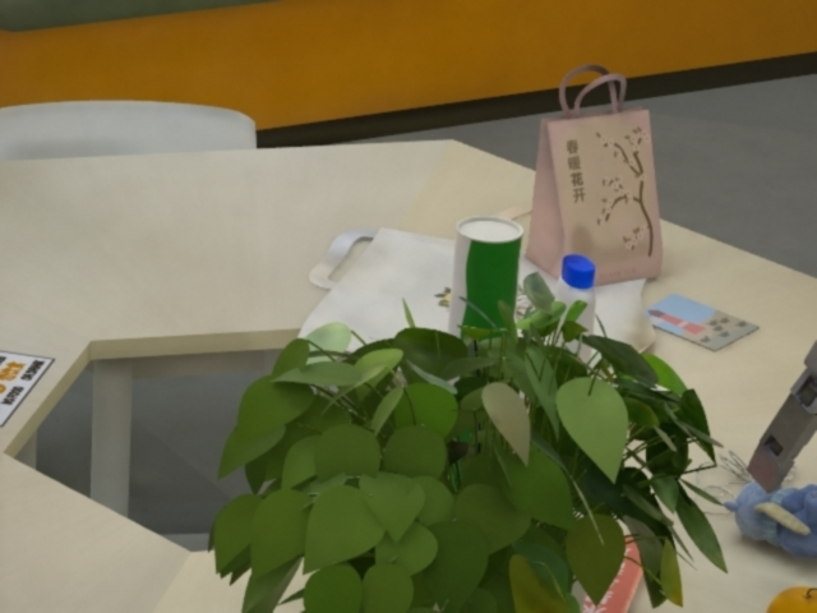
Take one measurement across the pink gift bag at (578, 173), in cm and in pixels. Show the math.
Real size ≈ 15.9 cm
Opposite edges: (536, 169), (656, 183)
Apparent size = √((656 - 536)² + (183 - 169)²) = 121 px
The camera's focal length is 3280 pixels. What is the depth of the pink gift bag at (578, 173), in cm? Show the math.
Distance = focal length · real size / apparent size = 3280 · 15.9 / 121 = 431.0 cm
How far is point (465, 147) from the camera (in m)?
4.60
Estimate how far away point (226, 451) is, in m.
2.98
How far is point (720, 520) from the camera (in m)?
3.59
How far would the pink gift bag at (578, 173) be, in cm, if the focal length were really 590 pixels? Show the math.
Distance = focal length · real size / apparent size = 590 · 15.9 / 121 = 77.5 cm
